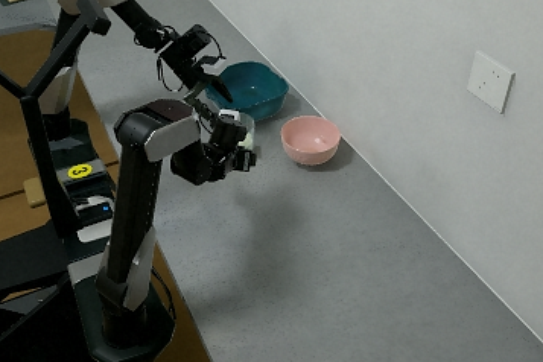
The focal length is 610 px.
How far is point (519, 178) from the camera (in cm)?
107.3
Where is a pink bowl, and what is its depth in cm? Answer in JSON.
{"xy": [301, 137], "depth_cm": 160.0}
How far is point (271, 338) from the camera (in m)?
1.144
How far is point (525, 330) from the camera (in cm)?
114.5
